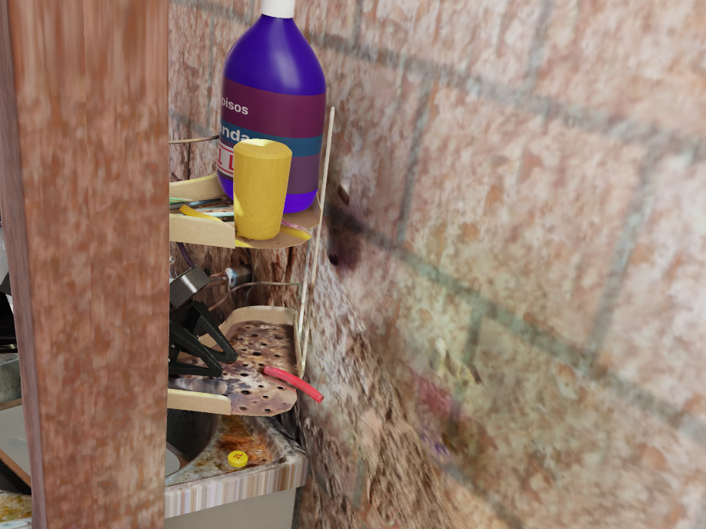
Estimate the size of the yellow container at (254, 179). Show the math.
Physical size: about 10.6 cm
Opposite edges: (261, 239), (263, 139)
Size in pixels = sqrt((263 - 261)^2 + (239 - 139)^2) = 100 px
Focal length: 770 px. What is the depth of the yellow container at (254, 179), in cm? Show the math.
Depth = focal length * physical size / size in pixels = 770 * 10.6 / 100 = 81.6 cm
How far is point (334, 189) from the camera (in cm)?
99.7
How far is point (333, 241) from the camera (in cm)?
102.0
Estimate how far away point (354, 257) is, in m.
0.98
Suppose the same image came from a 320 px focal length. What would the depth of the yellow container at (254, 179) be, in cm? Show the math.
Depth = focal length * physical size / size in pixels = 320 * 10.6 / 100 = 33.9 cm
